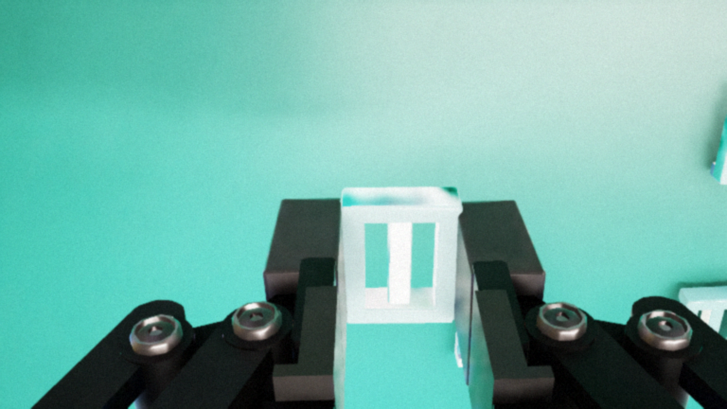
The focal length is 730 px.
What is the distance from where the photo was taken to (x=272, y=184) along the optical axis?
5.96 inches

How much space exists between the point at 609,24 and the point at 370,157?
2.05 inches

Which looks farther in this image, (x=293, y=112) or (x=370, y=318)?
(x=293, y=112)

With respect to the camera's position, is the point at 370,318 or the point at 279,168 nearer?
the point at 370,318

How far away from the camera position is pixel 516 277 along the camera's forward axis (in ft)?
0.271

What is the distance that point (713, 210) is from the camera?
0.156 m

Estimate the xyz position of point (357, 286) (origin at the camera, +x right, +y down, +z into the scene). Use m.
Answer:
(-0.001, 0.011, 0.100)

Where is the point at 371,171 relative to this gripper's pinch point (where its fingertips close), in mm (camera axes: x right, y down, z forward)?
(-3, -11, 46)

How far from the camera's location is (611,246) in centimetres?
16.0

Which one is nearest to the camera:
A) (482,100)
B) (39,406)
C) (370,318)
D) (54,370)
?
(39,406)

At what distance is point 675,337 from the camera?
0.069 metres

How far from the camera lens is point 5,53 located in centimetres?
13.7

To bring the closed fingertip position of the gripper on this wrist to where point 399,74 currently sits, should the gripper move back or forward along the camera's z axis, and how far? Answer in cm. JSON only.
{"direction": "forward", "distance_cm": 3.5}

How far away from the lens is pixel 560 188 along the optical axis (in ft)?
0.501

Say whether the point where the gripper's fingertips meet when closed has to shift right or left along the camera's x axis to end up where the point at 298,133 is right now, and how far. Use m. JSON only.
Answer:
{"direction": "left", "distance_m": 0.018}

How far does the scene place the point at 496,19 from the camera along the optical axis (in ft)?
0.442

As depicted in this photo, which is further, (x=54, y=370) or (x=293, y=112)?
(x=54, y=370)

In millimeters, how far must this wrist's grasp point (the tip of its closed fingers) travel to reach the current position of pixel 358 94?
46

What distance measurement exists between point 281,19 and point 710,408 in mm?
98

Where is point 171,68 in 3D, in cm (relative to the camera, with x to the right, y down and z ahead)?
(-3.7, -2.6, 13.9)

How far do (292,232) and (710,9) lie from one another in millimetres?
95

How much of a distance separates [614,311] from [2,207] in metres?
0.138

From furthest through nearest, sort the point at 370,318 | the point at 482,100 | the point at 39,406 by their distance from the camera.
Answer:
the point at 482,100 > the point at 370,318 > the point at 39,406

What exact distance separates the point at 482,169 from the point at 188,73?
0.203 feet

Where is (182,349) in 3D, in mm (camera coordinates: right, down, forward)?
(-17, 14, 70)

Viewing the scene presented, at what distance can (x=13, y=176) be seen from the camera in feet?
0.492

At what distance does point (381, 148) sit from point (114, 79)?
0.177 ft
